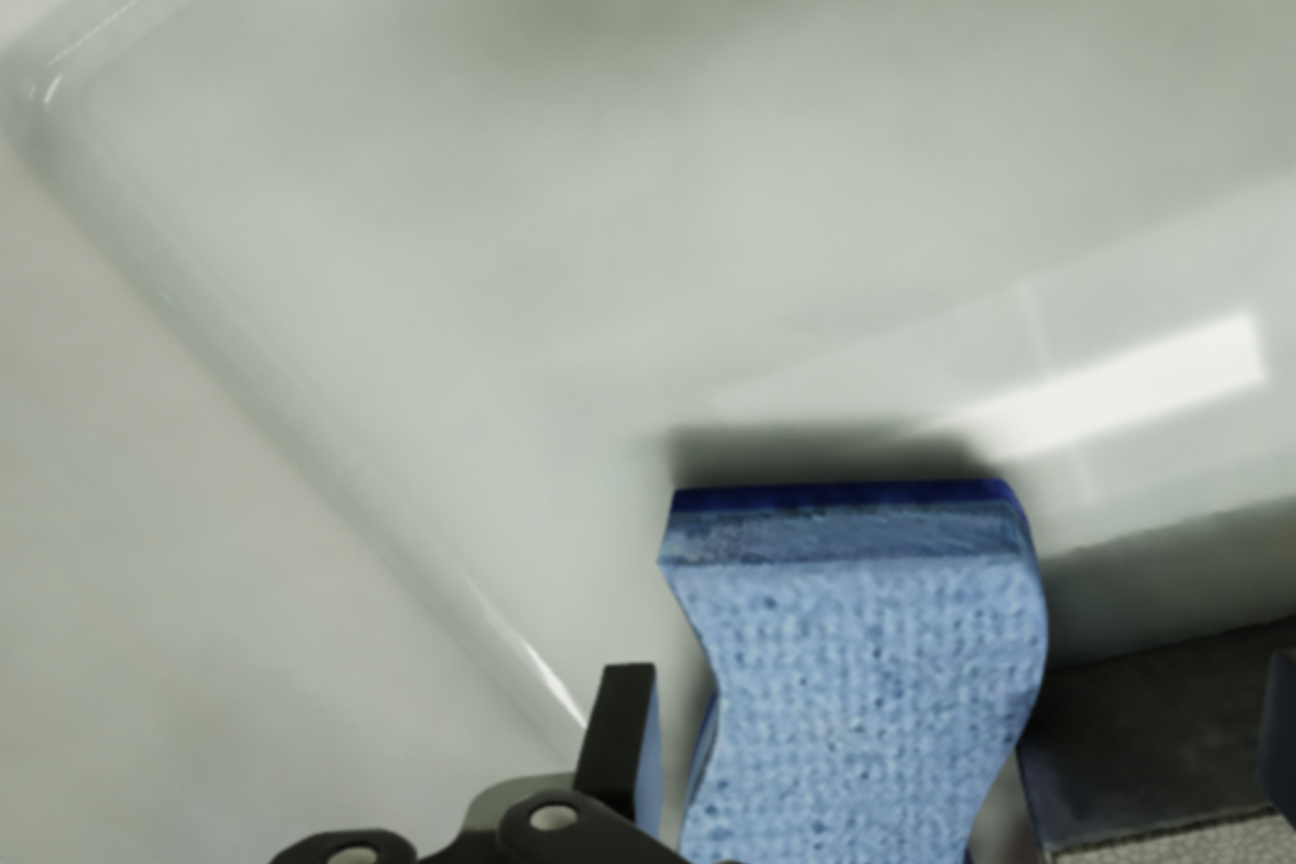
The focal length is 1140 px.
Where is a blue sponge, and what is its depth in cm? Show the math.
Position in the image: (933, 676)
Opposite edges: (703, 718), (1030, 711)
Size in the image = sqrt((1030 - 703)^2 + (718 - 711)^2) = 327 px
True size ≈ 6.5 cm
Distance from the camera = focal length * true size / size in the image = 1140 * 6.5 / 327 = 22.7 cm
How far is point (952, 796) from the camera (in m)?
0.232
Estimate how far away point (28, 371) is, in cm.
17.1
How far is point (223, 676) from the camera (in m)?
0.182
